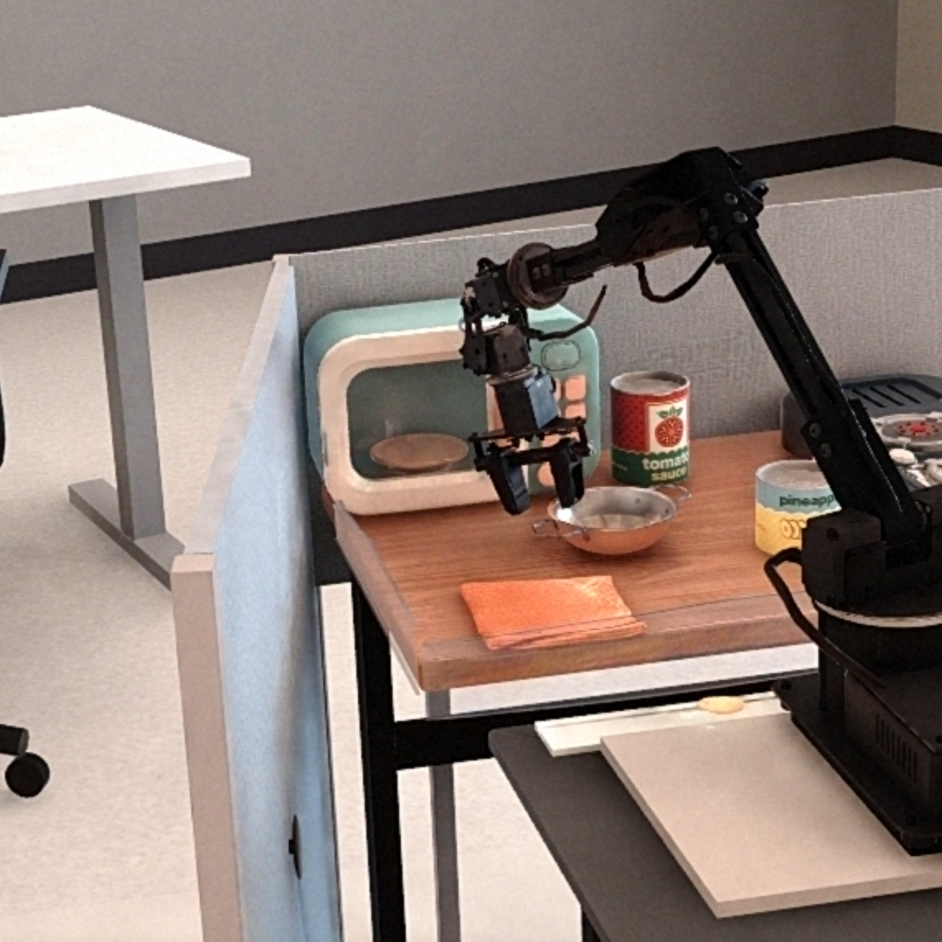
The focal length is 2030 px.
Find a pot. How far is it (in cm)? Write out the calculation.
Location: (584, 525)
Edges: (539, 522), (671, 518)
Span in pixels = sqrt((671 - 539)^2 + (522 - 518)^2) = 132 px
True span: about 9.8 cm
Depth = focal length * true span / span in pixels = 2030 * 9.8 / 132 = 150.7 cm
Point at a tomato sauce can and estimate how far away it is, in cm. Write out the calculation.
Location: (652, 405)
Edges: (610, 428), (689, 428)
Span in pixels = 689 - 610 = 79 px
True span: about 6.4 cm
Depth = focal length * true span / span in pixels = 2030 * 6.4 / 79 = 164.5 cm
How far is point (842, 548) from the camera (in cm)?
115.7
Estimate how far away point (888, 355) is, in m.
1.807
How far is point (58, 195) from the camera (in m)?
2.962
